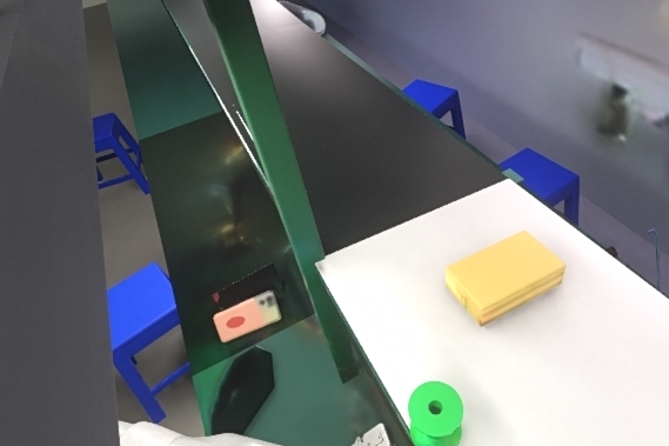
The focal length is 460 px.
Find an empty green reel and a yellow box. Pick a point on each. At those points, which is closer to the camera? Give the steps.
Empty green reel: at (427, 427), depth ≈ 55.9 cm
Yellow box: at (486, 280), depth ≈ 73.4 cm
Depths: 55.9 < 73.4
Closer to the camera: empty green reel
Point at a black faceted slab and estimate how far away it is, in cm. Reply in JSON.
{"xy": [246, 372], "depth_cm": 118.5}
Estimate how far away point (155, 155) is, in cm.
204.6
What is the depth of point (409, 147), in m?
1.139
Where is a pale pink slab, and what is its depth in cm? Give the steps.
Pixel: (258, 310)
Edge pixels: (216, 329), (277, 303)
Size in pixels = √((277 − 216)² + (329 − 303)²) = 66 px
True size ≈ 17.6 cm
Depth = focal length × true size ÷ size in pixels = 460 × 17.6 ÷ 66 = 122.7 cm
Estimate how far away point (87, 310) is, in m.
0.225
